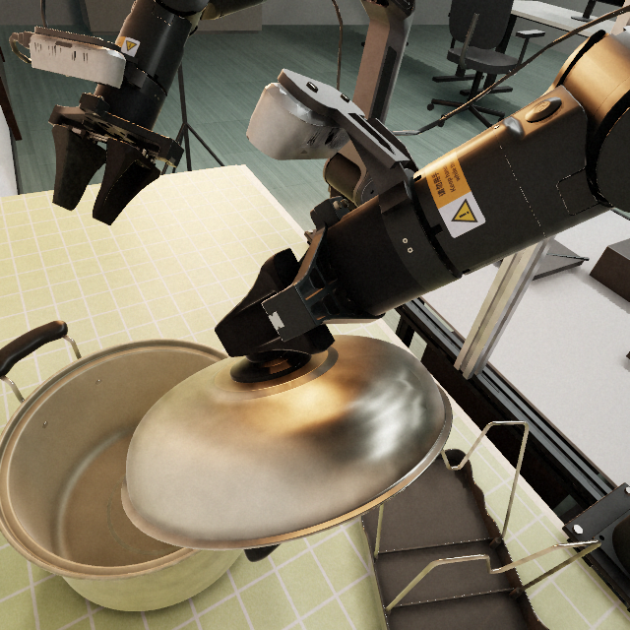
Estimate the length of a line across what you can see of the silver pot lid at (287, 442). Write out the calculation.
True span ≈ 18.8 cm
Opposite edges: (124, 478), (451, 407)
Apparent span = √((451 − 124)² + (478 − 407)²) = 335 px
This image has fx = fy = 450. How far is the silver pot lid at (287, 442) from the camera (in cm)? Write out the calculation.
Distance from the camera = focal length × true span ÷ apparent span = 450 × 18.8 ÷ 335 = 25.3 cm
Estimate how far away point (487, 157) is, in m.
0.188
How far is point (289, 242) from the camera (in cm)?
84.1
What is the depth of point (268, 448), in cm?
21.5
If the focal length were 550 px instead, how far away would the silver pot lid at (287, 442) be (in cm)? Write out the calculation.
Distance from the camera = focal length × true span ÷ apparent span = 550 × 18.8 ÷ 335 = 30.9 cm
